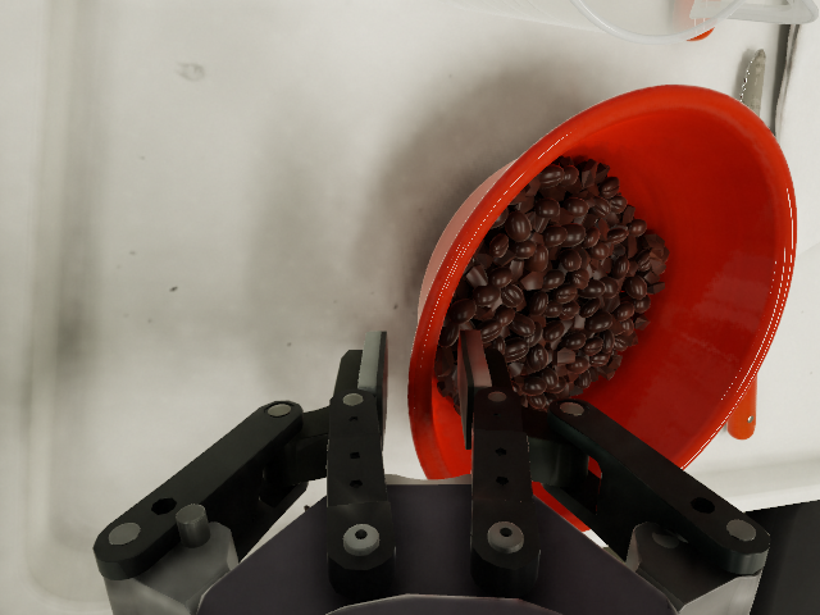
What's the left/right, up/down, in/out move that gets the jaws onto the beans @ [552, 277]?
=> right: 4.8 cm, up: 1.5 cm and forward: 3.1 cm
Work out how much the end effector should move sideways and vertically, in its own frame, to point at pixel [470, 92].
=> right: 1.6 cm and up: 7.8 cm
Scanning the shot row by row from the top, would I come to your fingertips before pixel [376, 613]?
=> yes
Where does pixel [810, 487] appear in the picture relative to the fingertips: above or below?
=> below
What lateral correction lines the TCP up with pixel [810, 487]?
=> right: 24.3 cm
